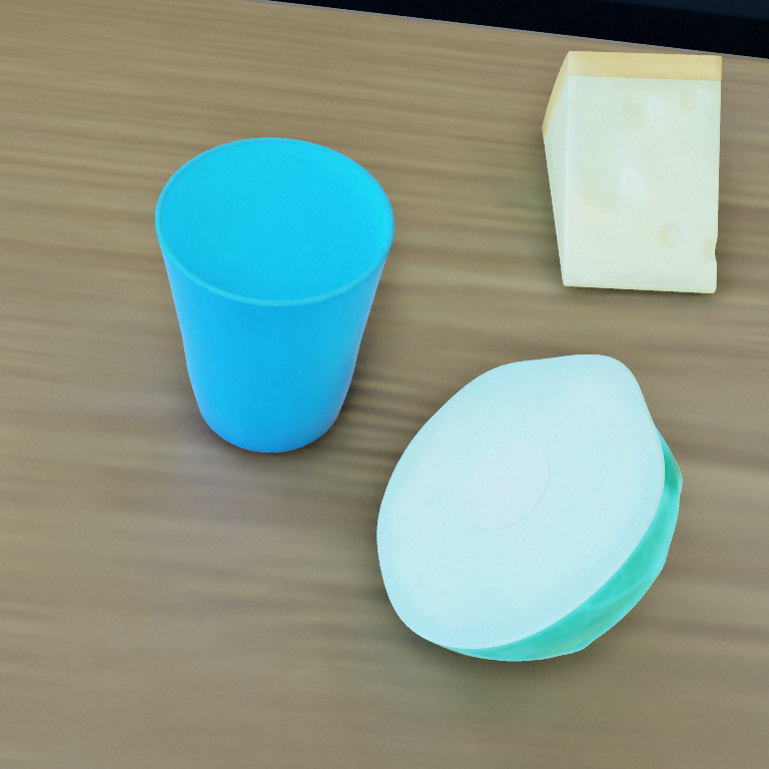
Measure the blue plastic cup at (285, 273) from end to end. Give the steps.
Real span ≈ 6.1 cm
Edge pixels: (255, 138), (322, 434)
Apparent span = sqrt((322 - 255)^2 + (434 - 138)^2) = 303 px
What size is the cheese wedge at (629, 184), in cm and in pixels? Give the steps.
Real span ≈ 5.7 cm
Edge pixels: (627, 289), (633, 53)
Apparent span = sqrt((633 - 627)^2 + (289 - 53)^2) = 236 px
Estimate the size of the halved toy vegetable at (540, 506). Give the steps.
Real span ≈ 5.6 cm
Edge pixels: (384, 584), (667, 444)
Apparent span = sqrt((667 - 384)^2 + (584 - 444)^2) = 316 px
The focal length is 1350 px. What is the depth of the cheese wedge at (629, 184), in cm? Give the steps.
Distance = focal length * real span / apparent span = 1350 * 5.7 / 236 = 32.6 cm
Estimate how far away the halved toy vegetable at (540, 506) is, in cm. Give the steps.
Distance = focal length * real span / apparent span = 1350 * 5.6 / 316 = 23.9 cm
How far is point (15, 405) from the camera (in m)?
0.280
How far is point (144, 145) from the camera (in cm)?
33.3
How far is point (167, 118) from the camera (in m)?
0.340
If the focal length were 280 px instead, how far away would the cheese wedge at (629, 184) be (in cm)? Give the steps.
Distance = focal length * real span / apparent span = 280 * 5.7 / 236 = 6.8 cm
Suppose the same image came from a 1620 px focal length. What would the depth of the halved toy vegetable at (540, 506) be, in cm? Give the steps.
Distance = focal length * real span / apparent span = 1620 * 5.6 / 316 = 28.7 cm
